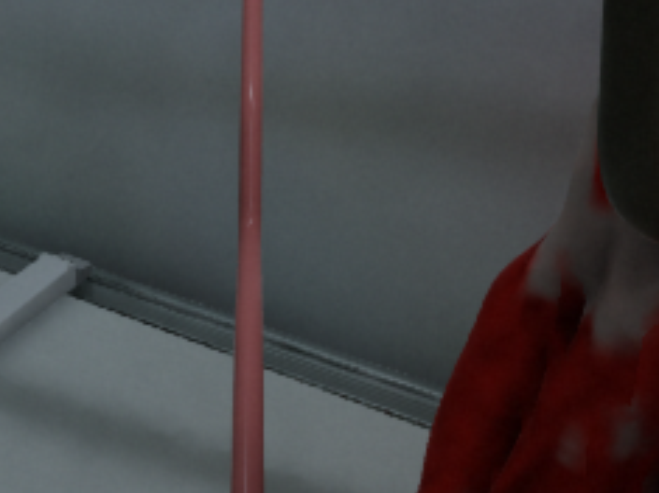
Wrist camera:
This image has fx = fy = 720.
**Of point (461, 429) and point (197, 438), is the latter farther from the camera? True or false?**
true

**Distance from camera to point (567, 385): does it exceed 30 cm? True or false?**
false

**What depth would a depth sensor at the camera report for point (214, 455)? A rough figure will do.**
43 cm

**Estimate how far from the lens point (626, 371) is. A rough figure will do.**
12 cm

